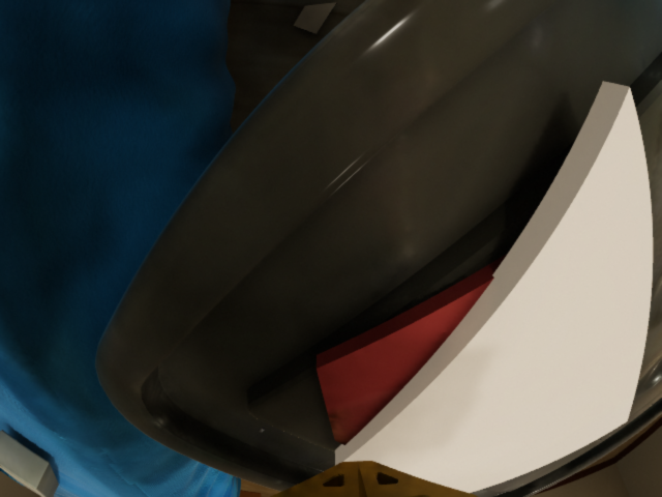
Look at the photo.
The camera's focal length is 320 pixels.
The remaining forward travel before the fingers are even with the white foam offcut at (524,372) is 2.0 centimetres.
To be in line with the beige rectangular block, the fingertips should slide 20.3 centimetres left.
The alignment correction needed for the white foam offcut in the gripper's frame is 6.2 centimetres right and 1.7 centimetres up.
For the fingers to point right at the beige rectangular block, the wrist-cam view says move down.
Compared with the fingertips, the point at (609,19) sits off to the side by 8.1 centimetres right.
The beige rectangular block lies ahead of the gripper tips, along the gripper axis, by 1.8 centimetres.
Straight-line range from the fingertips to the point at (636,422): 41.7 centimetres.
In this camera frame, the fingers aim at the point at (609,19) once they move up.
